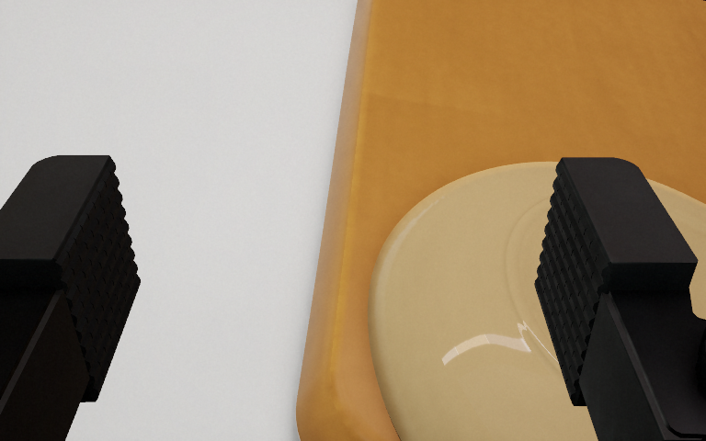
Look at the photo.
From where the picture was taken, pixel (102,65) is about 32.1 cm away.
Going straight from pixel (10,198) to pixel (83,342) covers 1.5 cm.
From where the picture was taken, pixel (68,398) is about 6.5 cm away.
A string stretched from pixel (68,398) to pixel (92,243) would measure 1.5 cm.
